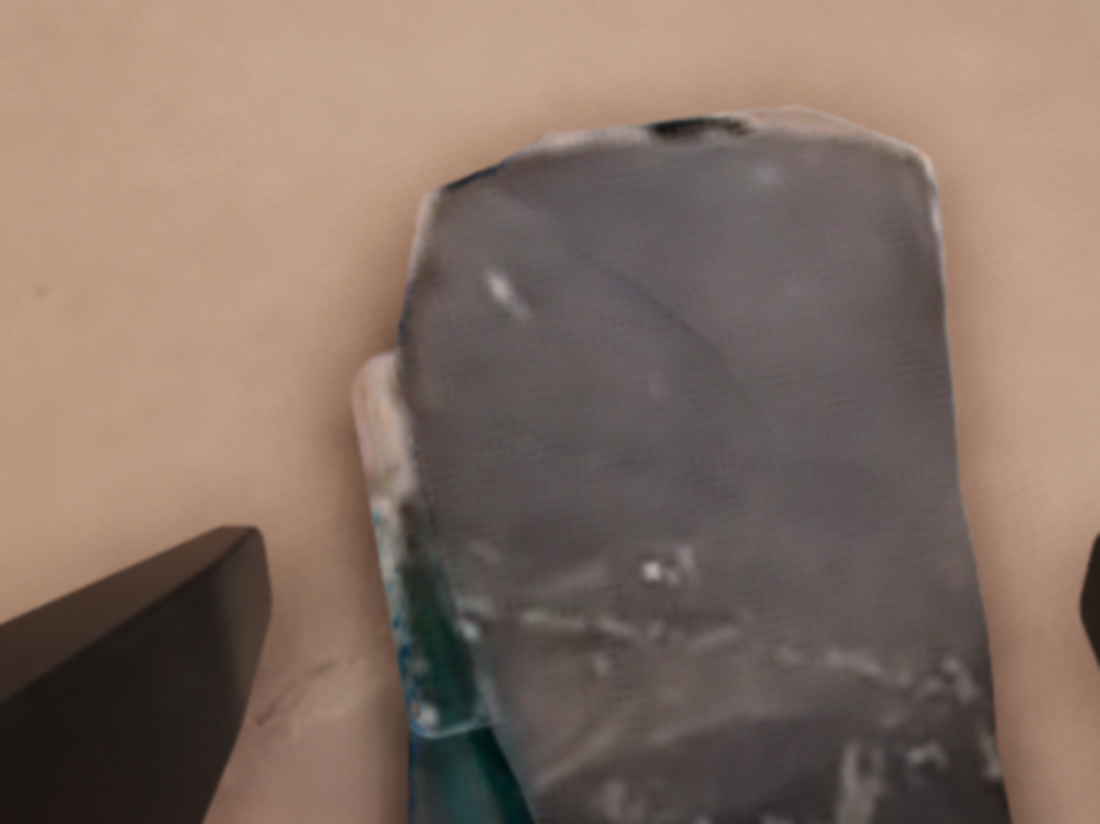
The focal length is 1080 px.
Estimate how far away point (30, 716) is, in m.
0.073
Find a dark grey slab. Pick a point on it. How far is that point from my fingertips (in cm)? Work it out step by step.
Where the fingertips would meet: at (673, 575), depth ≈ 11.5 cm
Dark grey slab: at (600, 656), depth ≈ 11.1 cm
Ahead = object depth - fingertip depth = 11.1 - 11.5 = -0.4 cm
Right of the fingertips ≈ -0.8 cm
Down from the fingertips ≈ 0.8 cm
Distance = sqrt(ahead^2 + right^2 + down^2) = sqrt((-0.4)^2 + (-0.8)^2 + 0.8^2) = 1.2 cm
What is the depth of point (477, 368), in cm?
12.0
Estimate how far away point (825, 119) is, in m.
0.130
